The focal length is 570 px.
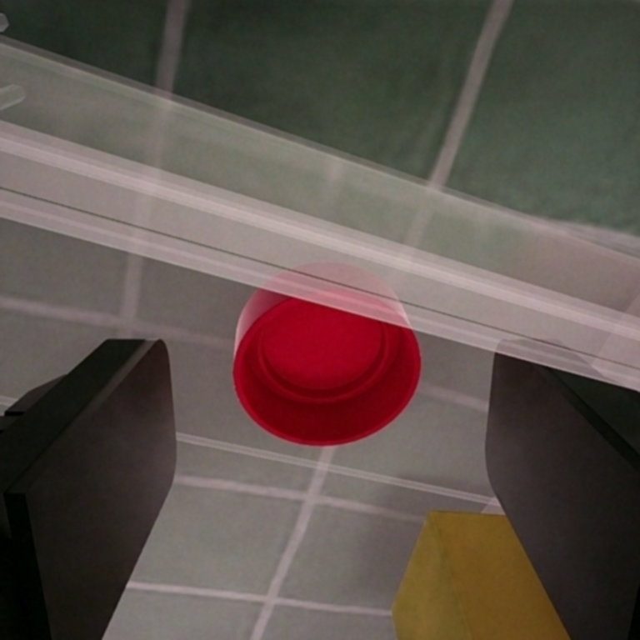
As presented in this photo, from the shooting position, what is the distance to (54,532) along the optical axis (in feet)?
0.149

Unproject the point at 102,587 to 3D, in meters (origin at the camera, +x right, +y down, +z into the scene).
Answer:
(-0.021, 0.026, 0.055)

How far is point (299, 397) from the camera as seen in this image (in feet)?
0.316

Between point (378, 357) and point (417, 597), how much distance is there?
2.23 inches

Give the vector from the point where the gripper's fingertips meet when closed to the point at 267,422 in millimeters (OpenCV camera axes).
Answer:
(-10, 3, 14)

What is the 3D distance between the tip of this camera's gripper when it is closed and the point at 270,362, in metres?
0.023

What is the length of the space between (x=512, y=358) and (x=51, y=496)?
0.174 feet

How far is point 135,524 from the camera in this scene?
0.065 m

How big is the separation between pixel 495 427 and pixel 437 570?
4.7 cm

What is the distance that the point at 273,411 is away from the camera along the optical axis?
0.307 feet

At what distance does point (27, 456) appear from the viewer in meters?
0.046

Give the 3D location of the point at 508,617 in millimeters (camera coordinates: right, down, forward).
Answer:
(33, 52, 98)

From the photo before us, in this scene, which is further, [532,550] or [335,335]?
[335,335]

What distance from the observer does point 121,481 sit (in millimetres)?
60

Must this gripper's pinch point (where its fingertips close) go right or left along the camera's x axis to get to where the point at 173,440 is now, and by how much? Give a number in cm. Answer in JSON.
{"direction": "left", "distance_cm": 2.2}

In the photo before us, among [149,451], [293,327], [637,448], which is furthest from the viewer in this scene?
[293,327]

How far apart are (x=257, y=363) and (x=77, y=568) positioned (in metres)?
0.049

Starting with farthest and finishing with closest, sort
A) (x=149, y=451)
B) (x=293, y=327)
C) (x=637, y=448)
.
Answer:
(x=293, y=327)
(x=149, y=451)
(x=637, y=448)

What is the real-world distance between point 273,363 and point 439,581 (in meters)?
0.054

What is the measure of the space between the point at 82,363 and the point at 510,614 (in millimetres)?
84

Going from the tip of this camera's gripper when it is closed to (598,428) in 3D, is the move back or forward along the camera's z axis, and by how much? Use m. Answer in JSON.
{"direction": "back", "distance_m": 0.025}

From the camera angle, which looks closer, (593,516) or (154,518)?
(593,516)

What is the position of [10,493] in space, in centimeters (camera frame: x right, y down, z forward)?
(-2.2, 1.3, 4.1)

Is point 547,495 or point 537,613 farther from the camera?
point 537,613

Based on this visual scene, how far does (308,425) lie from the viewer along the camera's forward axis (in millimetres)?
95

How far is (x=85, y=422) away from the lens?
0.051 meters

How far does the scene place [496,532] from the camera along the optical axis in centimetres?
11.5
